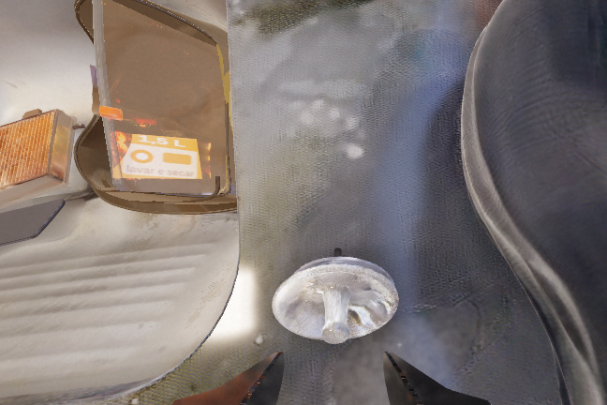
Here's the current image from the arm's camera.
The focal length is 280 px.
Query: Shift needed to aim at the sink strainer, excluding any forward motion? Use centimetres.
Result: 0.4 cm to the left and 0.9 cm up
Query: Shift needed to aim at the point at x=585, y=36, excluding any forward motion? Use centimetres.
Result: 9.3 cm to the right and 10.9 cm up
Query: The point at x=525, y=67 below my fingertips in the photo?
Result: no
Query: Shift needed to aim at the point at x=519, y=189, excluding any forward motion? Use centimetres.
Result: 7.6 cm to the right and 5.4 cm up
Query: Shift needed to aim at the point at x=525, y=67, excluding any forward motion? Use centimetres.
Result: 7.6 cm to the right and 10.2 cm up
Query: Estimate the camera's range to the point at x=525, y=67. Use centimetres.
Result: 11.0 cm
